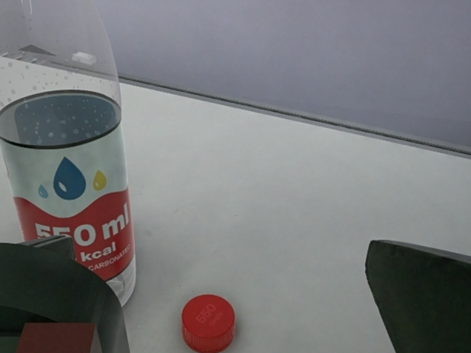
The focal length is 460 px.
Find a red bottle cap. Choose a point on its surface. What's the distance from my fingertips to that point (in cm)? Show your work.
Where the fingertips would meet: pixel (217, 234), depth ~ 13.4 cm
Red bottle cap: pixel (206, 330), depth ~ 25.7 cm
Forward = object depth - fingertip depth = 25.7 - 13.4 = 12.3 cm
Right of the fingertips ~ -0.1 cm
Down from the fingertips ~ 7.6 cm
Total distance = sqrt(forward**2 + right**2 + down**2) = sqrt(12.3**2 + (-0.1)**2 + 7.6**2) = 14.5 cm
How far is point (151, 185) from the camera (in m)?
0.400
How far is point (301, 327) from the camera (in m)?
0.274
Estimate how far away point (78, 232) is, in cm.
23.6
